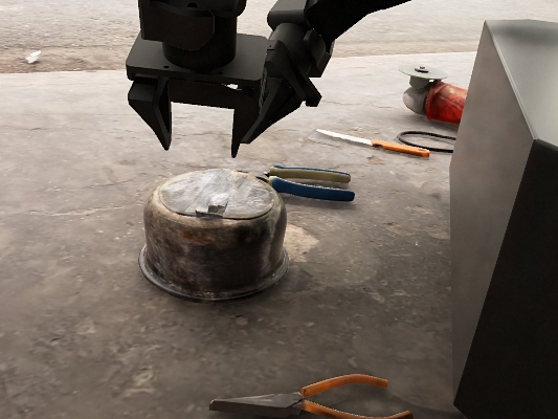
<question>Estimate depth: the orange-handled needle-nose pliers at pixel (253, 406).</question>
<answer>Looks like 451 millimetres.</answer>
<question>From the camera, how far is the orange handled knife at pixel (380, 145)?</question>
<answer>1012 millimetres or so.</answer>
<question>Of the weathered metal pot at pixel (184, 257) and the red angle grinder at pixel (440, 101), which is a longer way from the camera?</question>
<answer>The red angle grinder lies farther out.</answer>
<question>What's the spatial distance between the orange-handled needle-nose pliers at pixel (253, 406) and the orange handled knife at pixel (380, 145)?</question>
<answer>I'd say 652 millimetres.</answer>
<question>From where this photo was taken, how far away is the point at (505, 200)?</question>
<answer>Its depth is about 380 millimetres.</answer>
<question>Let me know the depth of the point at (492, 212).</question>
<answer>Maybe 418 millimetres.</answer>
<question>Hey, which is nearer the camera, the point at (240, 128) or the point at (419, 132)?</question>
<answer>The point at (240, 128), I think.</answer>
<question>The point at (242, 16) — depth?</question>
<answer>Close to 2293 millimetres.</answer>
